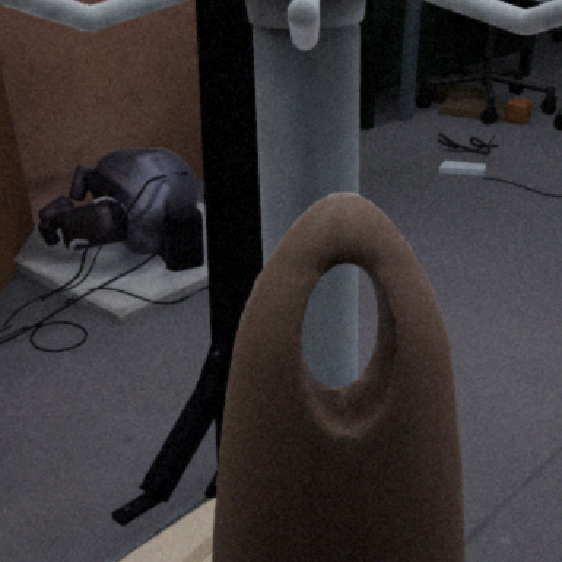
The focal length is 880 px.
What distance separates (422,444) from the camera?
0.238 feet

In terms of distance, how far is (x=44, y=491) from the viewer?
5.513 feet

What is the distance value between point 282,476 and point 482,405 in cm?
193.7

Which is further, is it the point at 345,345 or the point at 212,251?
the point at 212,251

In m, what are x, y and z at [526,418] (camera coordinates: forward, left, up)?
(1.893, -0.536, -0.300)

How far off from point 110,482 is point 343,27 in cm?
164.8

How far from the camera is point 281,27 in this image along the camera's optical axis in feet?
0.481

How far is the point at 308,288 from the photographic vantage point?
2.84 inches

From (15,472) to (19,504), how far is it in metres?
0.100

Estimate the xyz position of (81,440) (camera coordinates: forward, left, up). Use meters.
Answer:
(1.824, 0.414, -0.330)

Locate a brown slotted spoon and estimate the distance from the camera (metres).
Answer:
[316,542], 0.072 metres

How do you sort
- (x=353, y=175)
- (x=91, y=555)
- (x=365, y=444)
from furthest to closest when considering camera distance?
(x=91, y=555)
(x=353, y=175)
(x=365, y=444)

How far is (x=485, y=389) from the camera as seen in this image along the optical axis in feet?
6.546

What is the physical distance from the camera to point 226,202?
4.490 ft

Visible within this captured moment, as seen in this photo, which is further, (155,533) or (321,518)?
(155,533)

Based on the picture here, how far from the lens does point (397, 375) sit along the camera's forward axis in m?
0.071

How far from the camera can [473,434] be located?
6.039 feet

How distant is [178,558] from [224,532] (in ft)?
1.941
